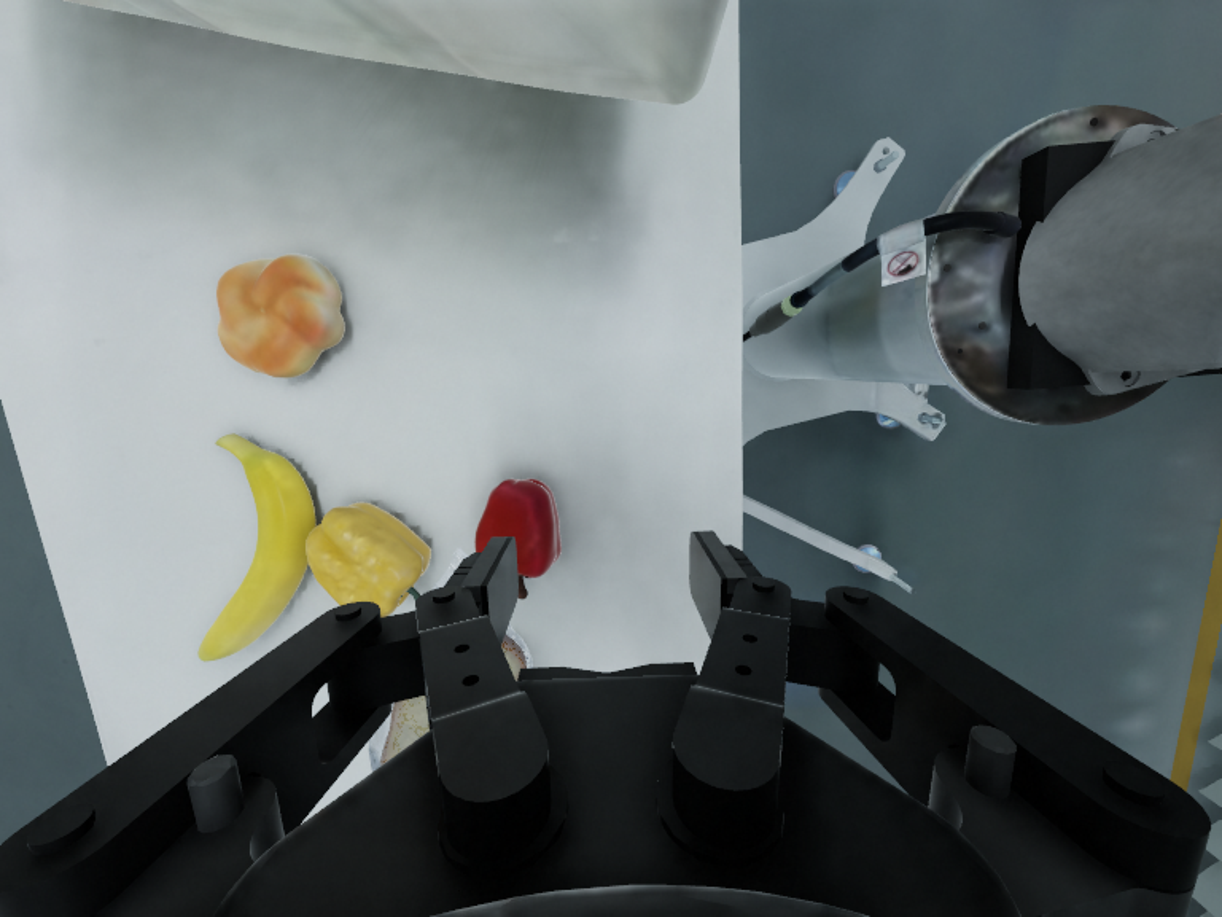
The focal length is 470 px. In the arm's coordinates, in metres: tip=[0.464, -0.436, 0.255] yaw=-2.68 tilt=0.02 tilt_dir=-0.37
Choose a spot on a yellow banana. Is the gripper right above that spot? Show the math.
Yellow banana: at (276, 586)
Going straight down, the gripper lands at: (604, 445)
Error right in the picture ≈ -0.265 m
Error up in the picture ≈ -0.103 m
Picture right, in the arm's axes = (cos(yaw), sin(yaw)) = (cos(-2.68), sin(-2.68)) = (-0.895, -0.445)
Picture up, in the arm's axes = (-sin(yaw), cos(yaw)) = (0.445, -0.895)
Move = error right × picture right + error up × picture up = -0.265 × (-0.895, -0.445) + (-0.103) × (0.445, -0.895) = (0.191, 0.210) m
New position = tip + move = (0.464, -0.436) + (0.191, 0.210) = (0.655, -0.226) m
Length of the move = √(0.191² + 0.210²) = 0.284 m
Lined up (within 0.02 m)? 0.284 ≥ 0.02, so no
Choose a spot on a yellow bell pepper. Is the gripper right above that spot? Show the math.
Yellow bell pepper: at (341, 564)
Going straight down, the gripper lands at: (604, 445)
Error right in the picture ≈ -0.199 m
Error up in the picture ≈ -0.076 m
Picture right, in the arm's axes = (cos(yaw), sin(yaw)) = (cos(-2.68), sin(-2.68)) = (-0.895, -0.445)
Picture up, in the arm's axes = (-sin(yaw), cos(yaw)) = (0.445, -0.895)
Move = error right × picture right + error up × picture up = -0.199 × (-0.895, -0.445) + (-0.076) × (0.445, -0.895) = (0.144, 0.157) m
New position = tip + move = (0.464, -0.436) + (0.144, 0.157) = (0.608, -0.279) m
Length of the move = √(0.144² + 0.157²) = 0.213 m
Lined up (within 0.02 m)? 0.213 ≥ 0.02, so no
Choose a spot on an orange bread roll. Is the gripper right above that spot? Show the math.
Orange bread roll: at (268, 309)
Going straight down, the gripper lands at: (604, 445)
Error right in the picture ≈ -0.241 m
Error up in the picture ≈ 0.110 m
Picture right, in the arm's axes = (cos(yaw), sin(yaw)) = (cos(-2.68), sin(-2.68)) = (-0.895, -0.445)
Picture up, in the arm's axes = (-sin(yaw), cos(yaw)) = (0.445, -0.895)
Move = error right × picture right + error up × picture up = -0.241 × (-0.895, -0.445) + 0.110 × (0.445, -0.895) = (0.265, 0.009) m
New position = tip + move = (0.464, -0.436) + (0.265, 0.009) = (0.729, -0.427) m
Length of the move = √(0.265² + 0.009²) = 0.265 m
Lined up (within 0.02 m)? 0.265 ≥ 0.02, so no
